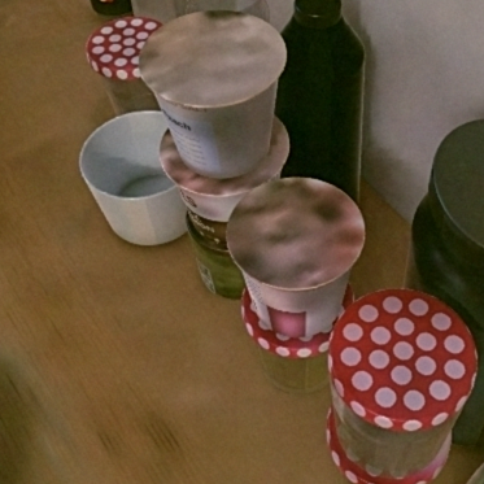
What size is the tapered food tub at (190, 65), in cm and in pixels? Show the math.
Real size ≈ 10.8 cm
Edges: (190, 14), (262, 160)
Size in the image = sqrt((262 - 190)^2 + (160 - 14)^2) = 163 px
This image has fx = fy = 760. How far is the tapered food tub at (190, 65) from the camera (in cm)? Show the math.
Distance = focal length * real size / size in the image = 760 * 10.8 / 163 = 50.4 cm
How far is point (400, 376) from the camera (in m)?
0.38
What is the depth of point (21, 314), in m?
0.62
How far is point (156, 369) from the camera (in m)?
0.59
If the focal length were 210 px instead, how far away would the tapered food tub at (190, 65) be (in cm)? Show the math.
Distance = focal length * real size / size in the image = 210 * 10.8 / 163 = 13.9 cm
